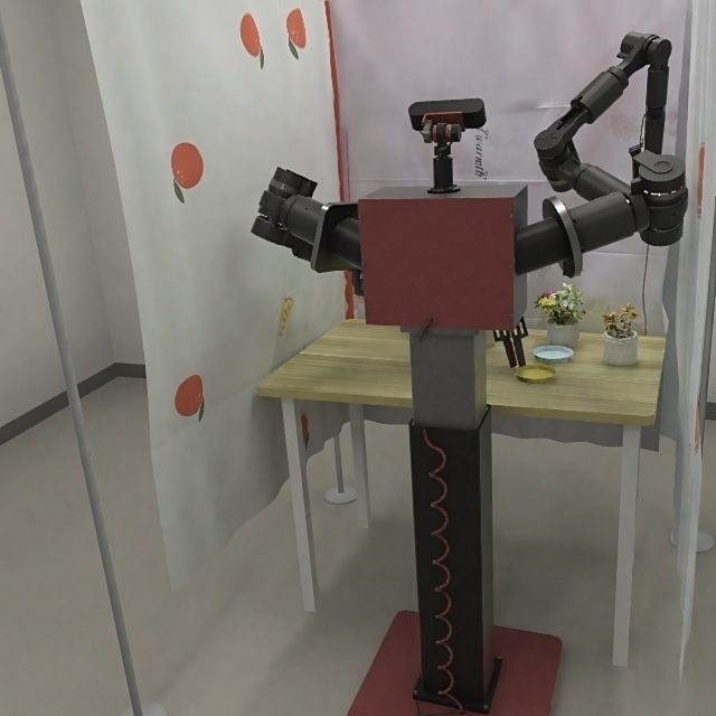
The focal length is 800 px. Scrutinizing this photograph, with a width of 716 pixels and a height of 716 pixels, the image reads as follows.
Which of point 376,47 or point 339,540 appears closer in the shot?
point 376,47

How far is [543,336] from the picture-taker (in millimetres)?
2377

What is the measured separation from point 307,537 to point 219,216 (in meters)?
0.966

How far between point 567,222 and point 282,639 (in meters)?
1.460

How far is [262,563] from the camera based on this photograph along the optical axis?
266.0 centimetres

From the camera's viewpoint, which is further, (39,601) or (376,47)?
(39,601)

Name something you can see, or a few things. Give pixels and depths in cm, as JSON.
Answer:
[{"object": "white pot", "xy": [625, 348], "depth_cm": 207.9}, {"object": "yellow saucer", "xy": [526, 370], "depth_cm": 211.2}, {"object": "small white saucer", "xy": [556, 351], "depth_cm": 223.4}]

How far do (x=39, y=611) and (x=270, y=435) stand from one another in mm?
962

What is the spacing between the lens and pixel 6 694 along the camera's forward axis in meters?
2.157

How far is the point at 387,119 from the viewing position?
2413 millimetres

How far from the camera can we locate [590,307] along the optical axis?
7.773 feet

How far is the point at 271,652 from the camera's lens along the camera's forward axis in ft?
7.350

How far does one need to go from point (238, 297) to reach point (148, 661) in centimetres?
107.1

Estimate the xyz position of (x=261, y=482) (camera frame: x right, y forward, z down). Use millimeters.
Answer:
(-274, 2255, 353)

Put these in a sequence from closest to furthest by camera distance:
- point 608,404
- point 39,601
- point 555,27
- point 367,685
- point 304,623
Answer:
point 608,404 → point 367,685 → point 555,27 → point 304,623 → point 39,601

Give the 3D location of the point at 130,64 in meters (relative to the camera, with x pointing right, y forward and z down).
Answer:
(-0.461, 1.612, -0.594)

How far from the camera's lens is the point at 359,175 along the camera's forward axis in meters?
2.513

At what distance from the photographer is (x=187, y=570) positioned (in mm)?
1959
